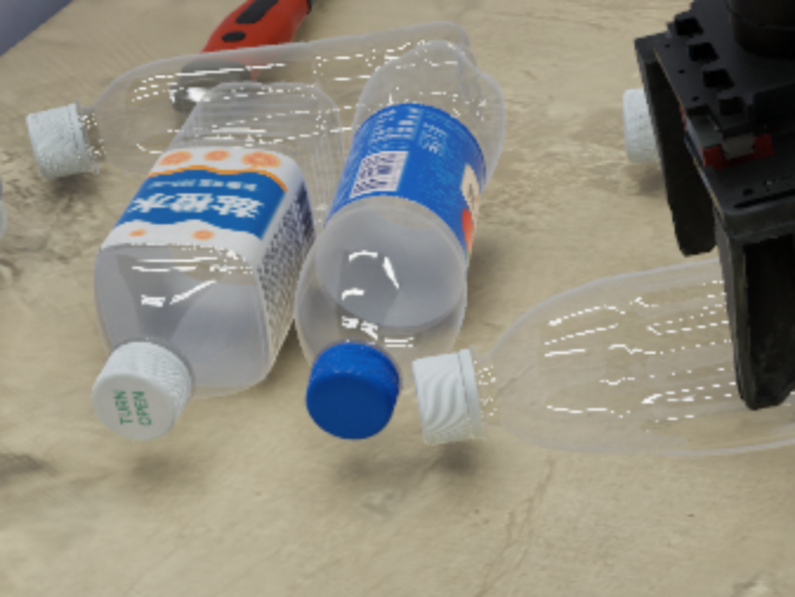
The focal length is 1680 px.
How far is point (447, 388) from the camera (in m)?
0.559
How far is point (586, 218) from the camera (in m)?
0.720
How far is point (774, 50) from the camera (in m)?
0.496
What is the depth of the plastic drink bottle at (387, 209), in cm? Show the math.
True size ≈ 5.5 cm
Edge pixels: (334, 194), (474, 236)
Size in pixels = √((474 - 334)² + (236 - 194)²) = 146 px
Depth = focal length · true size / size in pixels = 1680 · 5.5 / 146 = 63.3 cm
